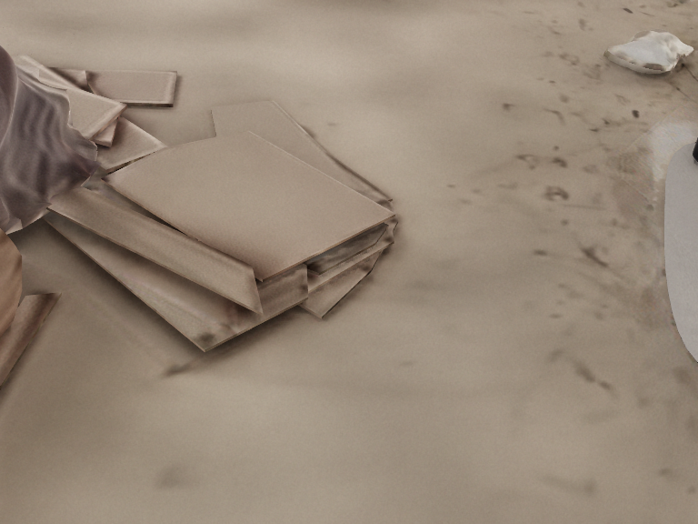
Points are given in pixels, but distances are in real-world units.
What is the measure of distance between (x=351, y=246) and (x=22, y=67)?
0.291m

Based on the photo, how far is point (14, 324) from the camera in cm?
69.7

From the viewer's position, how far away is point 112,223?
0.749 meters

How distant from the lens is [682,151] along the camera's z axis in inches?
36.44

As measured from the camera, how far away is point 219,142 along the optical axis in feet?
2.823

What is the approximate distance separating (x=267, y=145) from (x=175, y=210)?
0.391 feet

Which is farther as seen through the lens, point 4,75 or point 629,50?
point 629,50

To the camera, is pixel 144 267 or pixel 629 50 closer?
pixel 144 267

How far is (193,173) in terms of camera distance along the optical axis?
0.820 m

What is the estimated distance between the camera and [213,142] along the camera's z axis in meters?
0.860

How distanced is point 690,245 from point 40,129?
50.4cm

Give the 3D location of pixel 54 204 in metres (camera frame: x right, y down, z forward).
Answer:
(-0.214, -0.042, 0.763)

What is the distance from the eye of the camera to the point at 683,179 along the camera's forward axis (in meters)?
0.890

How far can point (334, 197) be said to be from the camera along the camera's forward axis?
0.805m

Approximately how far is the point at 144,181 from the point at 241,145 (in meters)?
0.094

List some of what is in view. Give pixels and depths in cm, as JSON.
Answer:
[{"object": "beige panel", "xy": [249, 196], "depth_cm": 79.9}, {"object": "small crumpled white tissue", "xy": [665, 51], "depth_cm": 103.7}]

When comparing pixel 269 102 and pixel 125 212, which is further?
pixel 269 102

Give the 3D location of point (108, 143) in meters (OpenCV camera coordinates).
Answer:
(-0.197, -0.097, 0.860)
